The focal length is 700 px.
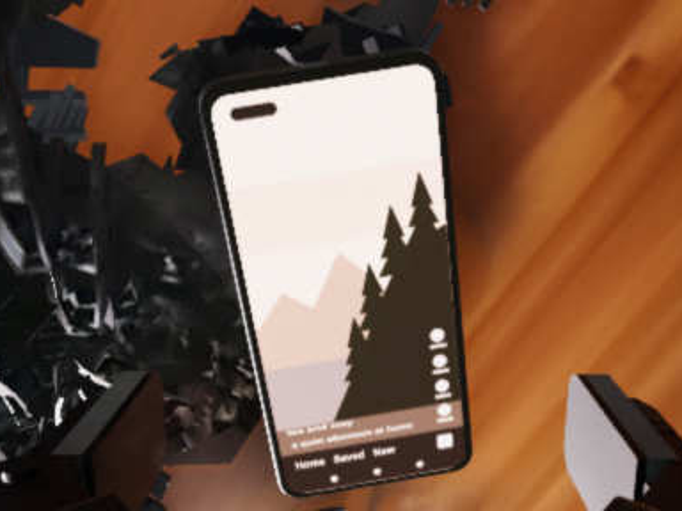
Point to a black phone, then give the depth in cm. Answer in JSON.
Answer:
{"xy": [317, 286], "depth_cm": 24.9}

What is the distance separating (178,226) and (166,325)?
4.0 cm

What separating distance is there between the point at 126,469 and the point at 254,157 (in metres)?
0.126

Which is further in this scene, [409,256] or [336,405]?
[336,405]

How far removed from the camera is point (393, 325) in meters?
0.256

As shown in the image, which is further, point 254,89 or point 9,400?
point 9,400

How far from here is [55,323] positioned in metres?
0.268

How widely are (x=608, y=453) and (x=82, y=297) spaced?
0.681ft

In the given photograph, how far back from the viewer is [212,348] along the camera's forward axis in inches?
11.20

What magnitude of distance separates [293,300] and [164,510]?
0.124 meters

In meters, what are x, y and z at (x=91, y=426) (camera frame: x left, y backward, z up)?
(0.042, -0.120, -0.029)

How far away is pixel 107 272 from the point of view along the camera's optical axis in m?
0.255

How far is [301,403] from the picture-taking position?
266mm

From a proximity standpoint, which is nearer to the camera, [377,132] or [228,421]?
[377,132]

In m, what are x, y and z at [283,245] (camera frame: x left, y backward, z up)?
(0.020, -0.242, 0.003)

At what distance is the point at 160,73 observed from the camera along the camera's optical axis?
0.229 m

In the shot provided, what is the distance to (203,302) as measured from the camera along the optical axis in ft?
0.914

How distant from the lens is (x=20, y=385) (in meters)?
0.274
